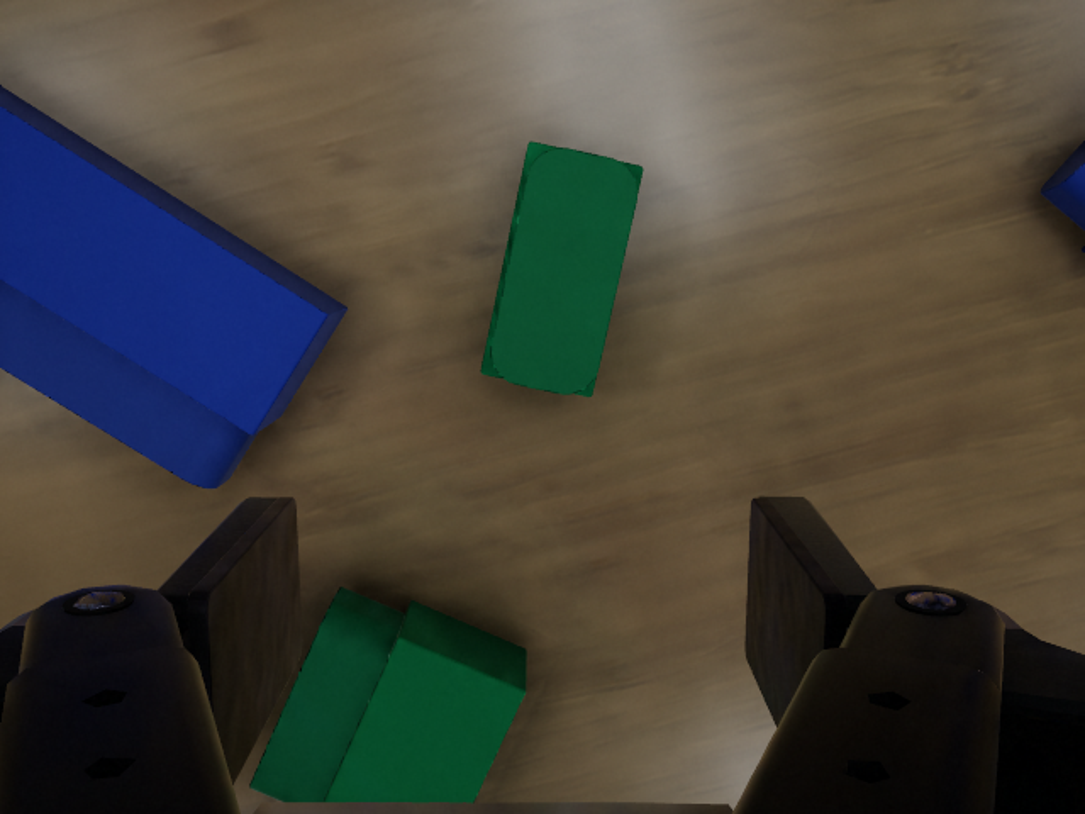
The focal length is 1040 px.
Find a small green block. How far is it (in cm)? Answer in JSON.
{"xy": [568, 323], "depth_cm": 26.1}
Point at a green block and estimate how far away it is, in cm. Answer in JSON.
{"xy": [429, 691], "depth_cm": 28.3}
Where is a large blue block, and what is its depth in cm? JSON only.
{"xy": [109, 243], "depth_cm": 26.4}
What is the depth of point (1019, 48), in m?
0.291
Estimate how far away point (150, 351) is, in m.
0.269
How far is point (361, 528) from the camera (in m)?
0.309
